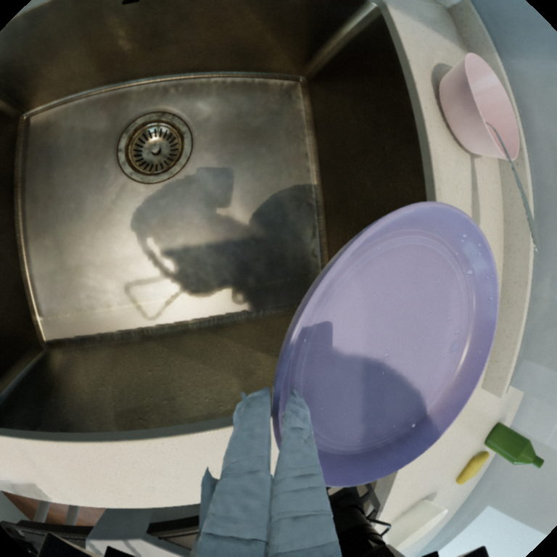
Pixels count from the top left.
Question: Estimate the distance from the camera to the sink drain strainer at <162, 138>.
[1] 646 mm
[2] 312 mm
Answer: [2] 312 mm

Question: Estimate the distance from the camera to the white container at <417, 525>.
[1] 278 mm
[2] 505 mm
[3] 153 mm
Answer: [1] 278 mm

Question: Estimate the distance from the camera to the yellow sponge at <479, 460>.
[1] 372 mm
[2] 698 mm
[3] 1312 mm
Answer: [1] 372 mm

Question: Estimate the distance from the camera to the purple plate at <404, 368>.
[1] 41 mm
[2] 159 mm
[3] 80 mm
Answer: [2] 159 mm

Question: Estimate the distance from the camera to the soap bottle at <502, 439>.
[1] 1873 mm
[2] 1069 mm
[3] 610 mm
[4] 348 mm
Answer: [4] 348 mm

